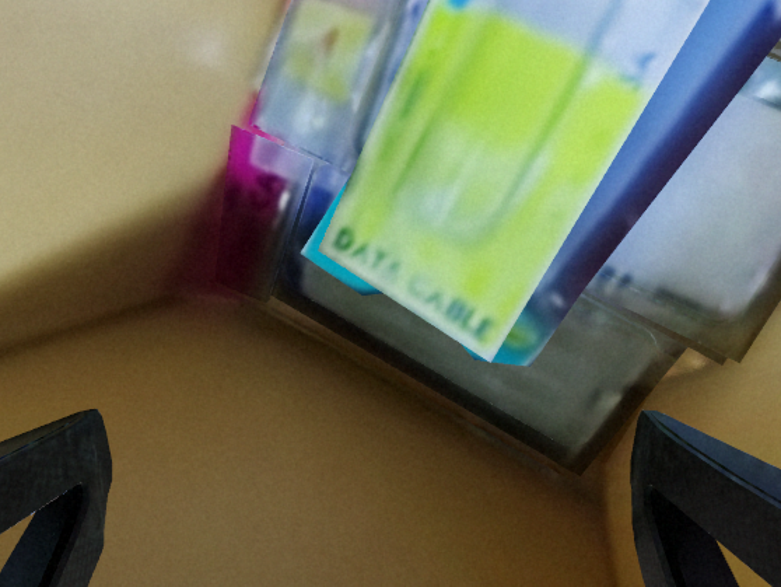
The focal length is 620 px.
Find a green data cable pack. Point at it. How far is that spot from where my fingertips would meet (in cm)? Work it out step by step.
Where the fingertips would meet: pixel (365, 446), depth: about 10.3 cm
Green data cable pack: pixel (465, 147), depth: about 21.5 cm
Forward = object depth - fingertip depth = 21.5 - 10.3 = 11.2 cm
Right of the fingertips: about 2.9 cm
Down from the fingertips: about -6.8 cm
Total distance = sqrt(forward^2 + right^2 + down^2) = sqrt(11.2^2 + 2.9^2 + (-6.8)^2) = 13.4 cm
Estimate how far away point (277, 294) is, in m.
0.325
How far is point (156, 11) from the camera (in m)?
0.191
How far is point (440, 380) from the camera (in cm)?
30.7
